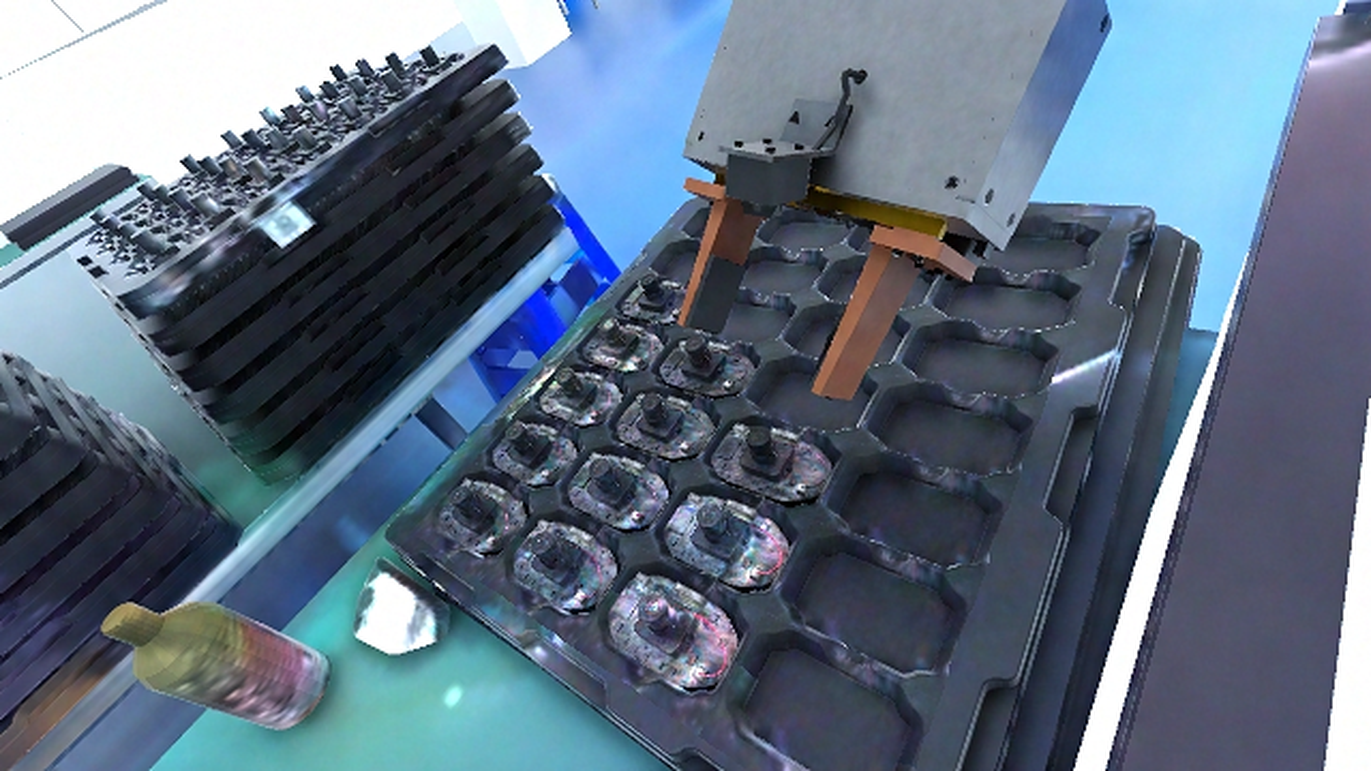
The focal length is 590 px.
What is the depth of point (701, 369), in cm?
38.8
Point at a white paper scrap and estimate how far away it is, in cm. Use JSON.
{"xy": [390, 594], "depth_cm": 38.1}
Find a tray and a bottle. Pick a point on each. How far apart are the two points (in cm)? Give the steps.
Tray: at (335, 129), depth ~ 58.9 cm
Bottle: at (268, 662), depth ~ 33.1 cm
Offset in the image plane ~ 42.6 cm
Depth offset = 58.9 - 33.1 = 25.8 cm
Straight-line distance = sqrt(offset in the image plane**2 + depth offset**2) = sqrt(42.6**2 + 25.8**2) = 49.8 cm
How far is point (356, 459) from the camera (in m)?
0.56
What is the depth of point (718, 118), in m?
0.27
